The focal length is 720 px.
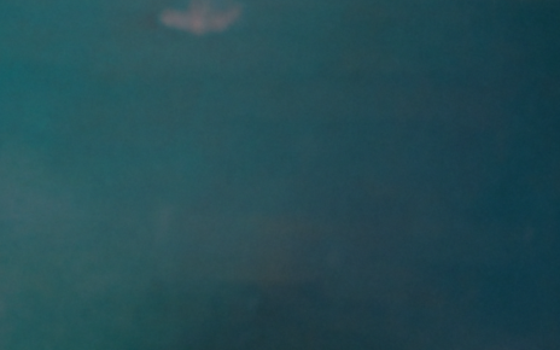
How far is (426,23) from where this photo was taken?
115mm

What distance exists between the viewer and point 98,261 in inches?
4.27

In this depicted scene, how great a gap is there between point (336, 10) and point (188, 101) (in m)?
0.027

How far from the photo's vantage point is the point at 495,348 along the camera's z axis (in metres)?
0.110

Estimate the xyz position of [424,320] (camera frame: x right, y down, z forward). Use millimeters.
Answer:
(22, 22, 110)

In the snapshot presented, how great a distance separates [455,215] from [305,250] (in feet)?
0.077

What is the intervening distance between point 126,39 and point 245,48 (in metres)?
0.019

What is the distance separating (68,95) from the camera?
0.111 m

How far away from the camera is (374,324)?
4.31 inches

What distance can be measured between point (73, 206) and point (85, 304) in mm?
15

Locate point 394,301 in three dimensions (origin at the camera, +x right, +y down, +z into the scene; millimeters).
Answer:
(17, 19, 110)

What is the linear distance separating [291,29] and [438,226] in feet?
0.124

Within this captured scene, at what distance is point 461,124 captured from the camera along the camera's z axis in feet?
0.372

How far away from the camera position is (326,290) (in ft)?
0.360

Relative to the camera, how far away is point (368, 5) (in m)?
0.115

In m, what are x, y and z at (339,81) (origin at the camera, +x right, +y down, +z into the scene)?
(0.009, -0.014, 0.113)

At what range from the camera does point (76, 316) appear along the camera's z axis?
108 mm
